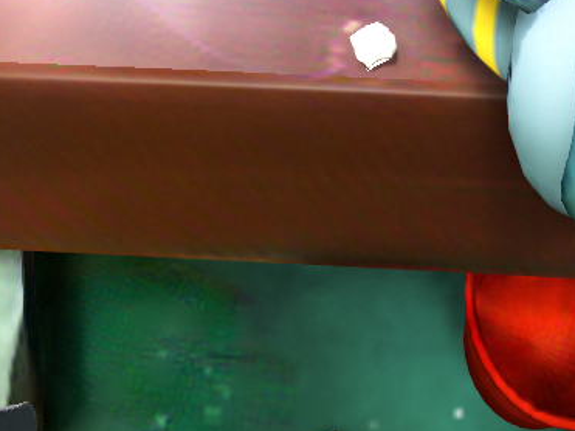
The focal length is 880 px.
Input: What's the range from the camera to the point at [295, 362]?
Output: 33.6 inches
Input: When you look at this photo, can you tell me which of the two, the point at [296, 362] or the point at [385, 51], is positioned farther away from the camera that took it?
Output: the point at [296, 362]
Input: Can you tell how far the point at [465, 351] is from the camera?
Output: 32.6 inches
Input: Compute the depth of the point at [161, 416] in camera coordinates.
Output: 33.0 inches
Input: Give the depth of the point at [391, 303] relative to the camera.
Output: 34.3 inches
Input: Depth estimate for the point at [457, 343], please.
Output: 33.5 inches
